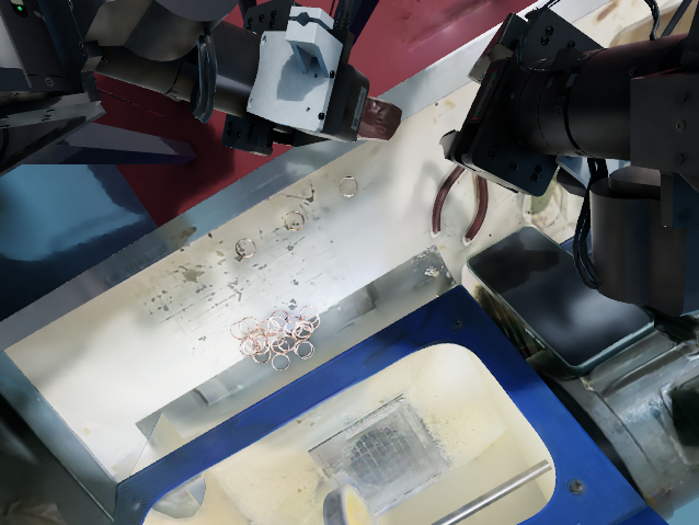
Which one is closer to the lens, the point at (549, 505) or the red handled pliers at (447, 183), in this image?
the point at (549, 505)

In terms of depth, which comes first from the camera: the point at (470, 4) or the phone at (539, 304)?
the phone at (539, 304)

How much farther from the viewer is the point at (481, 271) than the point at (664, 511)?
5.2 in

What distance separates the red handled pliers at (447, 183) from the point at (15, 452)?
21.4 in

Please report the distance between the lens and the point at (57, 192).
35.5 in

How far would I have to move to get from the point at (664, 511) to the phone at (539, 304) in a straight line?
7.2 in

